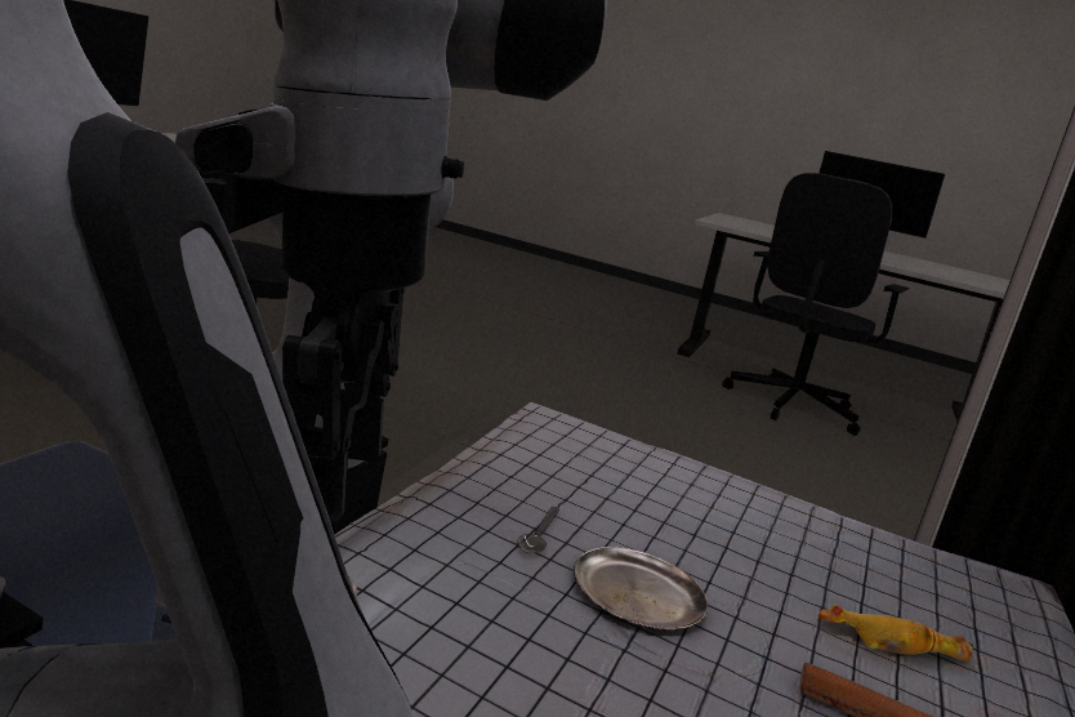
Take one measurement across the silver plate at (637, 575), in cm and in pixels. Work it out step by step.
Actual span ~ 13.8 cm
Edges: (575, 562), (706, 614)
Apparent span = sqrt((706 - 575)**2 + (614 - 562)**2) = 141 px
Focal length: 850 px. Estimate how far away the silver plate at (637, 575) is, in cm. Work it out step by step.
Distance from the camera = focal length * actual span / apparent span = 850 * 13.8 / 141 = 83.2 cm
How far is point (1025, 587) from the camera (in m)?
1.046
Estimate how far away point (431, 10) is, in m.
0.390
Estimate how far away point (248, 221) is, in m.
0.432
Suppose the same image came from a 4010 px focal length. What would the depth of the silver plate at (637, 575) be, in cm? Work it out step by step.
Distance from the camera = focal length * actual span / apparent span = 4010 * 13.8 / 141 = 392.5 cm
